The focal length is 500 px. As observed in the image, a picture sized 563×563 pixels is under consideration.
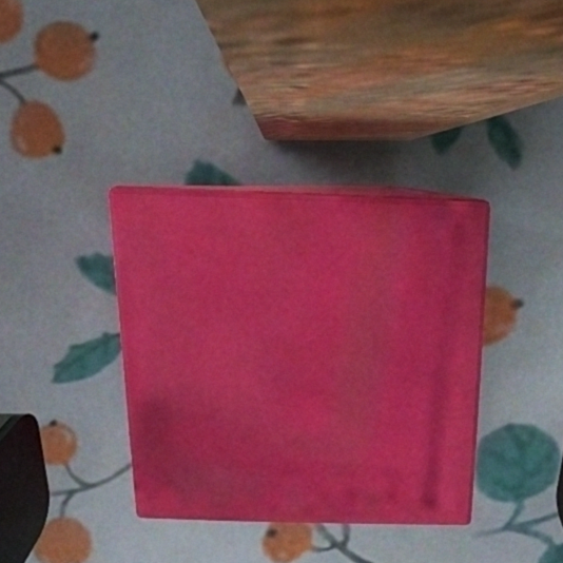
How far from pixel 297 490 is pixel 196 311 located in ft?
0.145

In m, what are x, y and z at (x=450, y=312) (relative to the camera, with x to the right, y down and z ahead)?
(0.034, 0.006, 0.102)

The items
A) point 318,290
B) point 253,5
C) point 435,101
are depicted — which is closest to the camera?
point 253,5

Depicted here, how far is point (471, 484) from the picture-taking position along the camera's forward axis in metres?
0.109

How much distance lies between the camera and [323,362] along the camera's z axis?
104 mm

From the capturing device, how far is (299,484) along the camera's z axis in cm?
10.9

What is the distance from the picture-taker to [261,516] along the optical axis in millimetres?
111

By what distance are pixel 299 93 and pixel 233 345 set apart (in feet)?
0.172

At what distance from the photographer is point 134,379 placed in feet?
0.345

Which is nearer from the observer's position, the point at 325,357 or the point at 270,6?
the point at 270,6

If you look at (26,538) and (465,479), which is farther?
(465,479)

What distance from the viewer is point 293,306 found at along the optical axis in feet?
0.334

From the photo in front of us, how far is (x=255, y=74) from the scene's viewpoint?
0.061 meters

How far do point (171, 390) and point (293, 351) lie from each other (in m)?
0.027

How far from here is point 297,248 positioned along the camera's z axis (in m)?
0.100

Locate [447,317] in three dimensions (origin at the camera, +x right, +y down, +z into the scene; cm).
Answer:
(3.4, 0.7, 10.2)

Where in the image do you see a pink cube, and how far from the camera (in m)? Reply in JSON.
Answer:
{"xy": [376, 341], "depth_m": 0.103}

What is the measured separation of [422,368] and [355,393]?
0.015 meters
